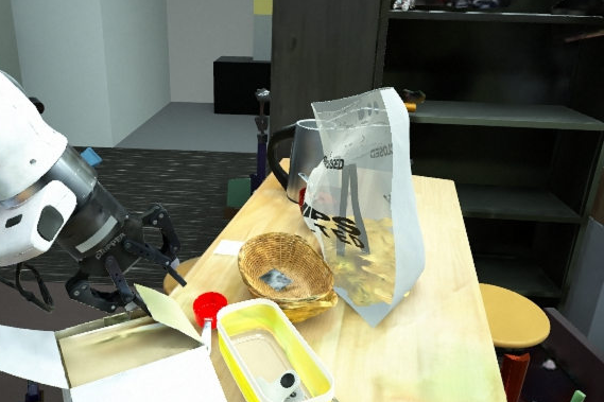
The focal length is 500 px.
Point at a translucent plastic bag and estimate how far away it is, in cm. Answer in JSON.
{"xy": [362, 168], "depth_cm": 84.9}
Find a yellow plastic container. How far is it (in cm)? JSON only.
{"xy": [263, 325], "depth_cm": 85.7}
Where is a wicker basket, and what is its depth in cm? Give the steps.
Position in the image: (308, 274)
Opposite edges: (240, 272), (326, 263)
Size in the image = sqrt((326 - 240)**2 + (272 - 263)**2) = 86 px
True size ~ 16.4 cm
Depth = focal length * true size / size in the image = 500 * 16.4 / 86 = 95.3 cm
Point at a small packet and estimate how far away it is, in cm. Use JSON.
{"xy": [277, 282], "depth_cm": 96.4}
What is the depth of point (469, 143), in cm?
228.1
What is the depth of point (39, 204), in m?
0.454
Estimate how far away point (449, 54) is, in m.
2.155
